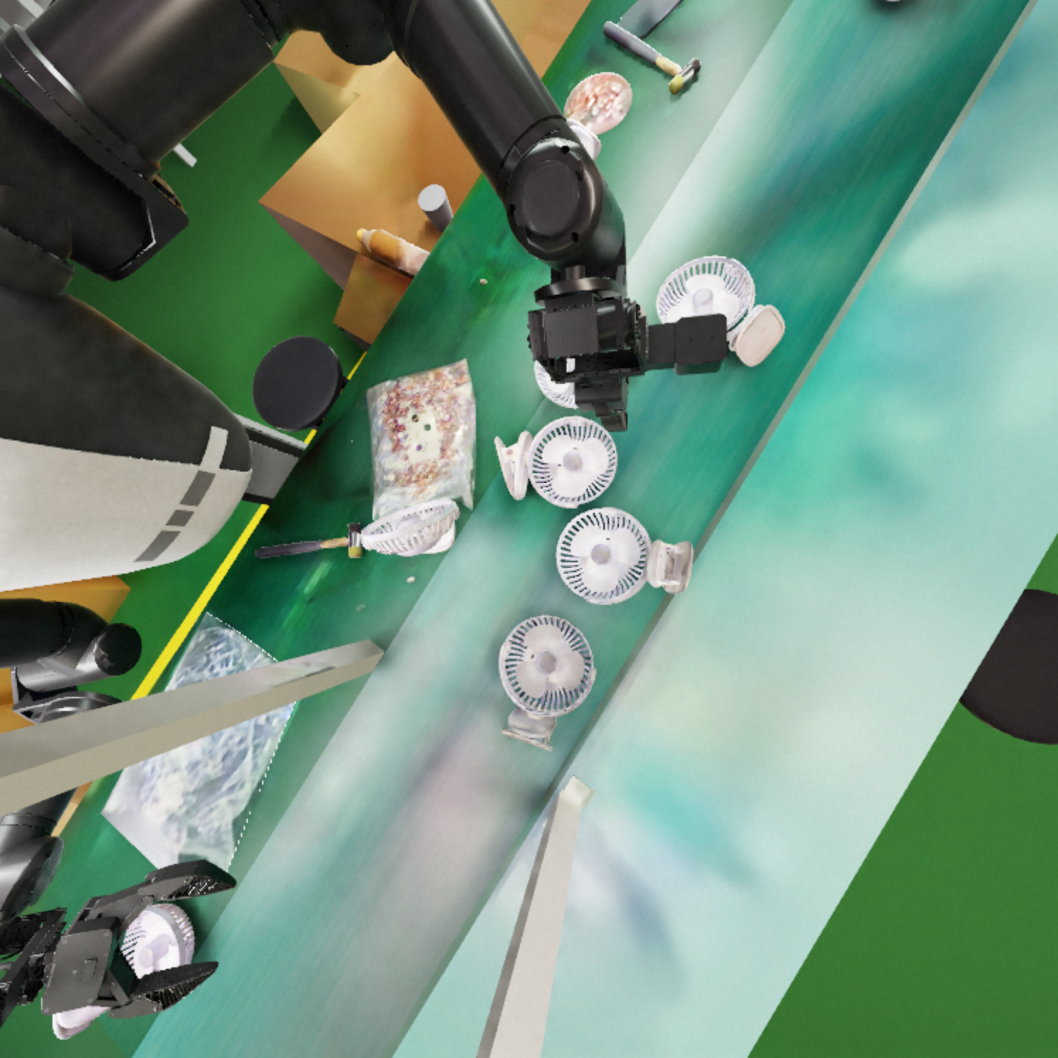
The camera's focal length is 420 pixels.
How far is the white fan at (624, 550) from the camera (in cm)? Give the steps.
Actual size: about 13.9 cm
Opposite edges: (624, 511), (624, 600)
Size in pixels = 600 - 511 = 89 px
Depth = focal length * actual size / size in pixels = 420 * 13.9 / 89 = 65.6 cm
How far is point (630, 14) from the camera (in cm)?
85.7
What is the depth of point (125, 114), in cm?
32.0
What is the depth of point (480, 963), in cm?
67.0
